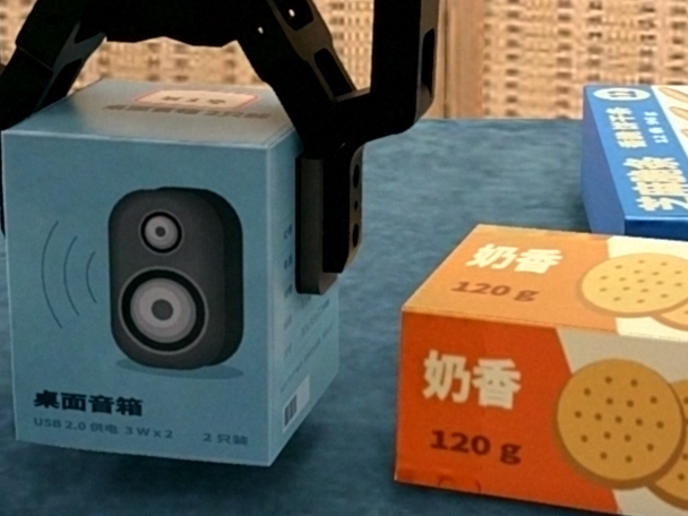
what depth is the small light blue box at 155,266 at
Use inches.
roughly 18.3 inches

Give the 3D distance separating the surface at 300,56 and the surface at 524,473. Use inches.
roughly 4.9 inches

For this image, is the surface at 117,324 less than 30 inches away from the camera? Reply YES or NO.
YES

